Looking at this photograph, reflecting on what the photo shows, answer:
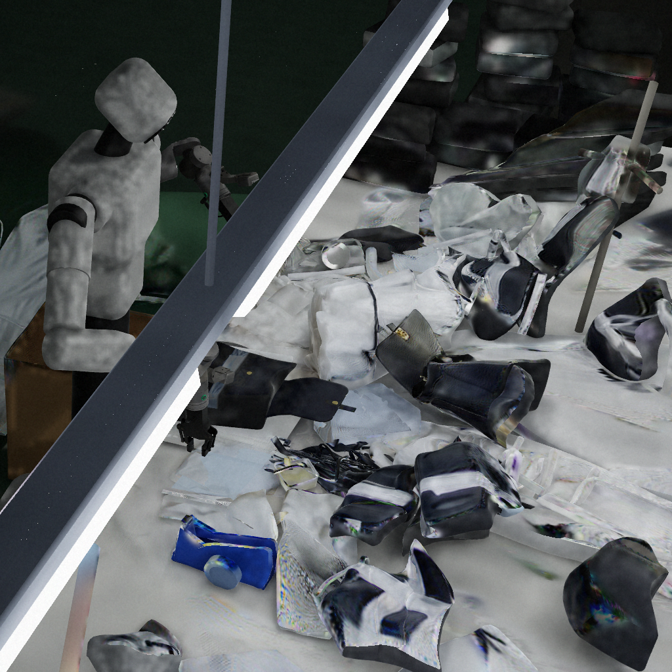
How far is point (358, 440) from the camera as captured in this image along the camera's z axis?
12.903 ft

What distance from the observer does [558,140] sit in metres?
4.74

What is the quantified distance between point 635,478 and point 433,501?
1.931 feet

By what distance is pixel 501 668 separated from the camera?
10.764 feet

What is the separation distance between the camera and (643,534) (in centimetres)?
364.8

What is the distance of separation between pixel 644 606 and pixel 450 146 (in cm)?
236.4

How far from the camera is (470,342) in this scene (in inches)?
165.34

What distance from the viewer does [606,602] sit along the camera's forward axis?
325.2cm

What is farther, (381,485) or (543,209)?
(543,209)

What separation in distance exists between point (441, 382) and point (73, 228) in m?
0.95

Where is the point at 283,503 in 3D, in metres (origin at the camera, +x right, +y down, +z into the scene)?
(-0.114, 0.364, 3.669)

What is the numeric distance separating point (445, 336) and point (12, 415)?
134.5 cm

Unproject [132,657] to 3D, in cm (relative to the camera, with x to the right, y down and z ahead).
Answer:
(-36.9, 58.2, 305.1)

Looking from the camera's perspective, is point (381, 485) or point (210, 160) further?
point (210, 160)

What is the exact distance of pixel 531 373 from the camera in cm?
394.0

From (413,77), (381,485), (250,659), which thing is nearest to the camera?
(250,659)

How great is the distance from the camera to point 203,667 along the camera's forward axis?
3.21 meters
